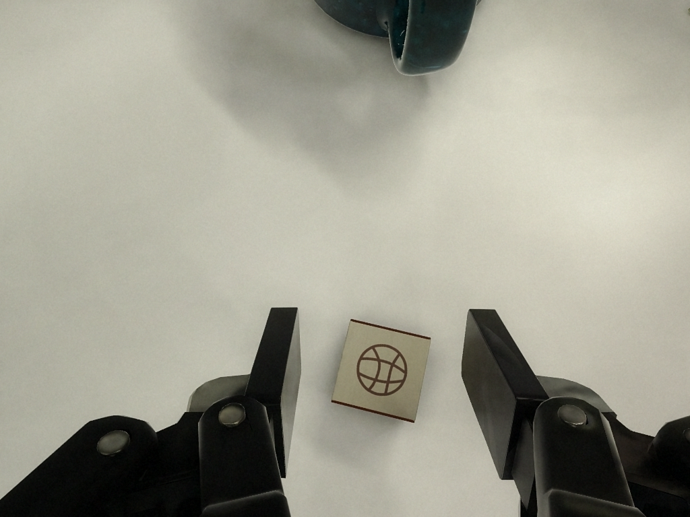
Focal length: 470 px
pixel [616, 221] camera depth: 20.6 cm
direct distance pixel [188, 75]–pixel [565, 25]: 18.4 cm
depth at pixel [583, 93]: 22.0 cm
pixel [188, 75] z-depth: 22.9 cm
